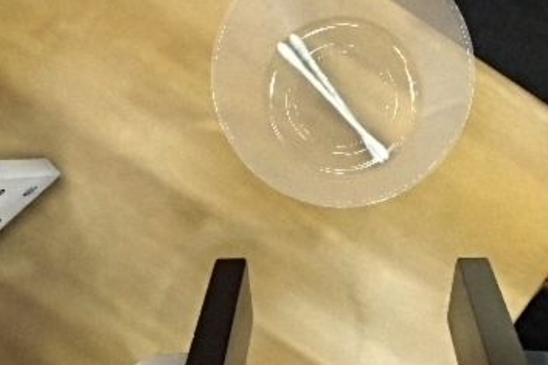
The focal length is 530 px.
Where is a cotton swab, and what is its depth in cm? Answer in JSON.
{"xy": [382, 152], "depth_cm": 25.8}
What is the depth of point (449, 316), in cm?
13.1
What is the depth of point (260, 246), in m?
0.279
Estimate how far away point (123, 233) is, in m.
0.280
